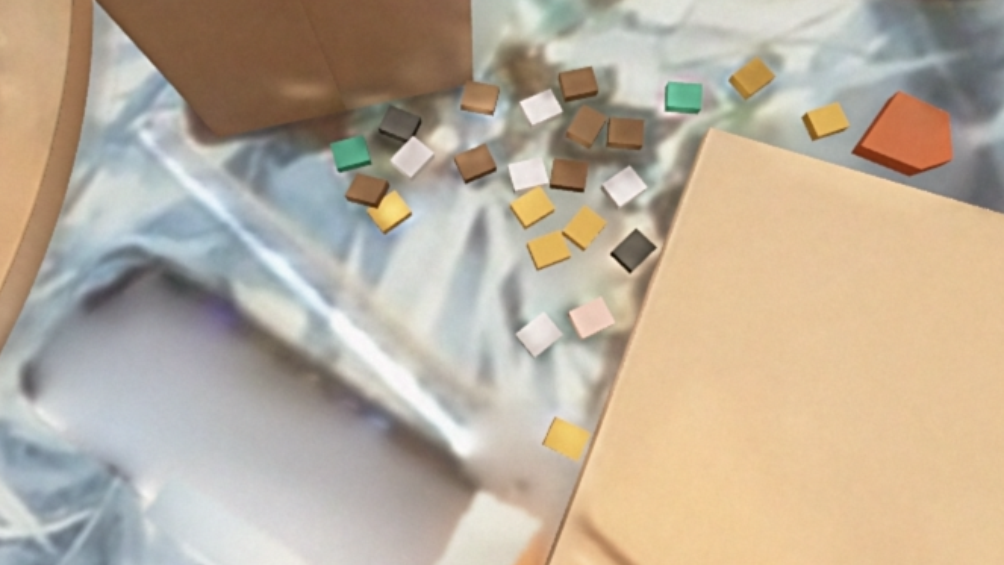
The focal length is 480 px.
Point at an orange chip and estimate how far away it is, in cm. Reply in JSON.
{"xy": [897, 147], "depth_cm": 14.6}
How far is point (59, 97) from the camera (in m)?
0.146
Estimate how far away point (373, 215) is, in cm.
14.5
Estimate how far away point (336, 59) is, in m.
0.134
